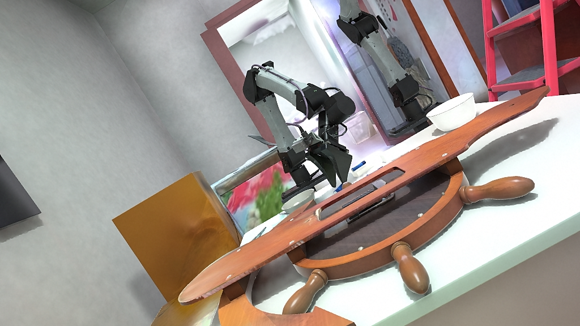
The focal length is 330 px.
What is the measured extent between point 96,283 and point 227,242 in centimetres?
68.6

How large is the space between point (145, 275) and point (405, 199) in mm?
1866

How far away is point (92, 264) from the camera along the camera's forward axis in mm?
1638

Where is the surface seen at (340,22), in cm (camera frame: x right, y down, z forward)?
(18.0, -50.5, 118.8)

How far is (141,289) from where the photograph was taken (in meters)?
1.866

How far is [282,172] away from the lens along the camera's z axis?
1641 mm

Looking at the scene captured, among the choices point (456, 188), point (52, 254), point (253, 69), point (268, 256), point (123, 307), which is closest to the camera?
point (456, 188)

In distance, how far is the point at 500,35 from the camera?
1844mm

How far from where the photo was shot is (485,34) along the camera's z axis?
5.102 ft

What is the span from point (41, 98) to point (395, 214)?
2244 millimetres

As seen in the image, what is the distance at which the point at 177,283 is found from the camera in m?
1.543

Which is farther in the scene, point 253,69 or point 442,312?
point 253,69

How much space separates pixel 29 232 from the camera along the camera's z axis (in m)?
1.413

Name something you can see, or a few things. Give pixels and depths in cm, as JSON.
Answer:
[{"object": "white round bowl", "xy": [440, 116], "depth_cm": 84.5}, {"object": "red folding step ladder", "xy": [517, 82], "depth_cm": 137.0}]

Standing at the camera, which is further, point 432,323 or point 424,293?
point 432,323

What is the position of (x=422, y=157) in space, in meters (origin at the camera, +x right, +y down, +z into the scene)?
(0.233, -0.009, 0.582)

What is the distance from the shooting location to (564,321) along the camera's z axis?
415 mm

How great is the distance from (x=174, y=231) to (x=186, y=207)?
12.8cm
